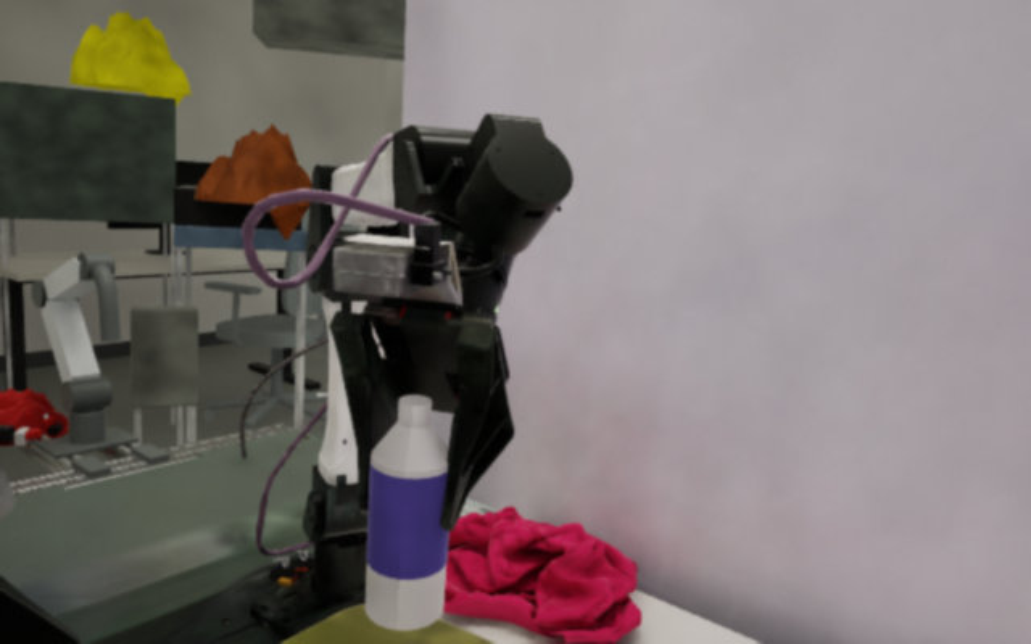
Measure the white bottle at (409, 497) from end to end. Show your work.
True span ≈ 14.5 cm
Opposite edges: (404, 630), (413, 394)
Span in pixels = √((413 − 404)² + (630 − 394)²) = 236 px
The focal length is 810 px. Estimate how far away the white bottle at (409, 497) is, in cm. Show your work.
Distance from the camera = focal length × true span / span in pixels = 810 × 14.5 / 236 = 49.8 cm
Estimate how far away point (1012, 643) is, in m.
0.753
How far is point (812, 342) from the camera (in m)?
0.846
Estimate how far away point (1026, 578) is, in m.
0.740
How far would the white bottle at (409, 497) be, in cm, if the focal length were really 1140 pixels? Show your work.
Distance from the camera = focal length × true span / span in pixels = 1140 × 14.5 / 236 = 70.0 cm
